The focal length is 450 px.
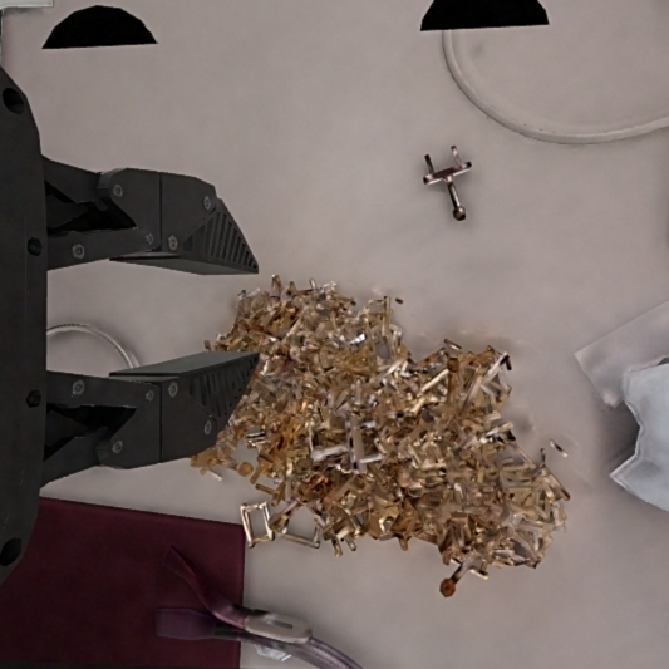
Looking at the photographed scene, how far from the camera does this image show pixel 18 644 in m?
0.305

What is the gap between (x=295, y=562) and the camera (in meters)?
0.270

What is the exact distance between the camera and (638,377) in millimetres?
216

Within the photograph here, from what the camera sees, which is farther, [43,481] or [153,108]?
[153,108]

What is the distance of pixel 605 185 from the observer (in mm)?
221

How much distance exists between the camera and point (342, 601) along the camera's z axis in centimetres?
26.6

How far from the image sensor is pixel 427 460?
0.766ft

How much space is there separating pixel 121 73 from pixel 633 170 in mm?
301

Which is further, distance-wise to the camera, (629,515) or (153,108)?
(153,108)

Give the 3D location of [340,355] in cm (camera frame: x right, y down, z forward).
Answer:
(0.5, 1.0, 23.4)

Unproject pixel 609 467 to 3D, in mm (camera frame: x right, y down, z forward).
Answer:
(146, 69, 231)

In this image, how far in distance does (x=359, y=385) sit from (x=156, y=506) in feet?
0.479

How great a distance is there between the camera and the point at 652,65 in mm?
211

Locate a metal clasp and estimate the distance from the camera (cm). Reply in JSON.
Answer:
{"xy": [457, 215], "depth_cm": 23.1}

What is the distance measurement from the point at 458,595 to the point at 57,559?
23.5cm

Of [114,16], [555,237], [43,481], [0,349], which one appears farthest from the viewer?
[555,237]

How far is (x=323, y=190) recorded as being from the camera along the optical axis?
0.252m

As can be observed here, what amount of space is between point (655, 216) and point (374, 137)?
0.157 m
